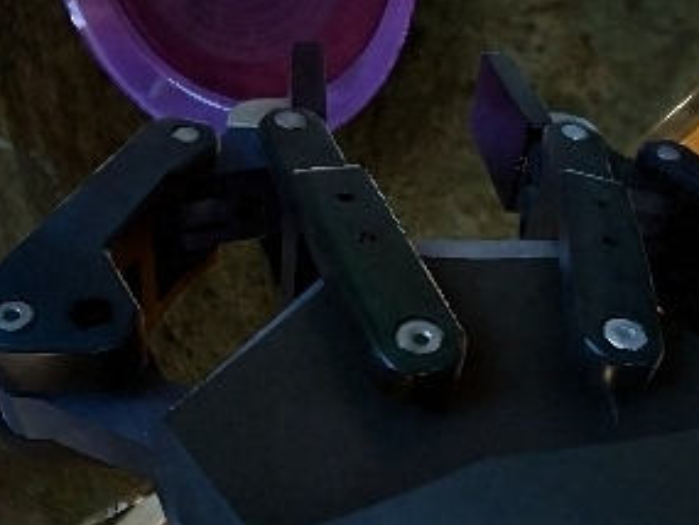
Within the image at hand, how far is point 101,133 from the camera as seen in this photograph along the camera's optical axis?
375 mm

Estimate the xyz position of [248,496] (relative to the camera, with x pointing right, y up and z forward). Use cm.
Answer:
(-1.0, -2.4, 6.8)

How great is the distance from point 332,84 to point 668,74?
135mm

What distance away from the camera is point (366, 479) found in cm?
7.1

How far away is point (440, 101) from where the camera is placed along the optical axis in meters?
0.270

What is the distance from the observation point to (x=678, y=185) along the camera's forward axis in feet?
0.391

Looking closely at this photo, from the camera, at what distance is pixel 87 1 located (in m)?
0.304

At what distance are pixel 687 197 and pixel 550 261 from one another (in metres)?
0.037

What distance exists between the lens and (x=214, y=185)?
11.6cm

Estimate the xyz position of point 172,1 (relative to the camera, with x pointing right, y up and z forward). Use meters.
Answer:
(-0.079, 0.118, 0.293)

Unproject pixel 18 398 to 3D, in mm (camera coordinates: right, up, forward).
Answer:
(-41, -18, 80)

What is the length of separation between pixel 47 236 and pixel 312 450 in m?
0.047

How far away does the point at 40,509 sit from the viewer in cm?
88.8

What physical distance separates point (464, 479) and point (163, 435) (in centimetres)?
3.9

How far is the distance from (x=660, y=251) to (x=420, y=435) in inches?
3.22

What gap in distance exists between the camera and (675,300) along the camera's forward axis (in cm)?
12.7

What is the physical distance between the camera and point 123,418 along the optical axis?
0.081m

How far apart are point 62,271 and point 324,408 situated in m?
0.038
